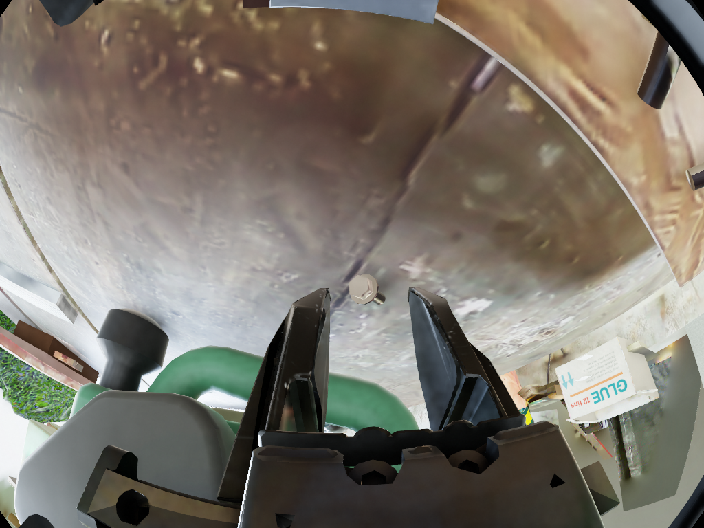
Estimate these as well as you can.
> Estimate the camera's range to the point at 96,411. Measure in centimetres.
7.4 centimetres
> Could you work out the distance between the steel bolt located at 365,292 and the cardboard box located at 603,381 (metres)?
0.961 metres
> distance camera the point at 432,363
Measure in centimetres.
7.3 centimetres
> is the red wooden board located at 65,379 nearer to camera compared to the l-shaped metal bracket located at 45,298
No
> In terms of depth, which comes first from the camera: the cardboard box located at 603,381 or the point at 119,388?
The point at 119,388
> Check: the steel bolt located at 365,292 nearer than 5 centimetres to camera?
No
